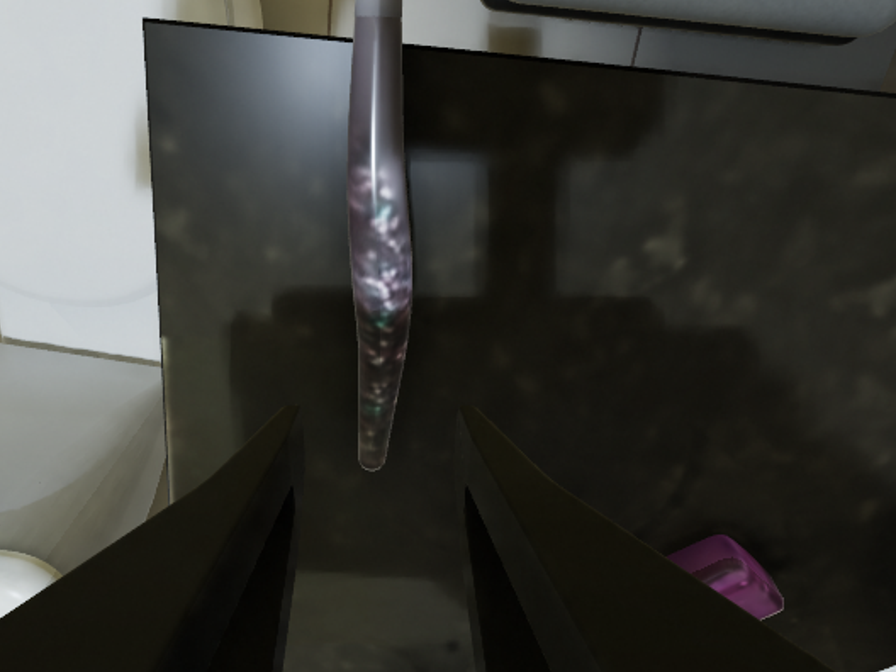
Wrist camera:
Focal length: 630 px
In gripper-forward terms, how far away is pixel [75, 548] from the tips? 20.2 cm.
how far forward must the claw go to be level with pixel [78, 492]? 24.3 cm.
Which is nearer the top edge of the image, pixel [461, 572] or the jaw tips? The jaw tips.
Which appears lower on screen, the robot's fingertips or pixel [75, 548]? Pixel [75, 548].
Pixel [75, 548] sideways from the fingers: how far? 21.0 cm to the left.
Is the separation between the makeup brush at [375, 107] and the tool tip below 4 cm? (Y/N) N.
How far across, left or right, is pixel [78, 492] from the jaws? 22.2 cm to the left.
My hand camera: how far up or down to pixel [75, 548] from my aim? 27.7 cm down.
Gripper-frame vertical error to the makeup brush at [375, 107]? 5.4 cm up.
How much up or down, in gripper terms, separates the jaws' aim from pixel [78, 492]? 26.7 cm down.
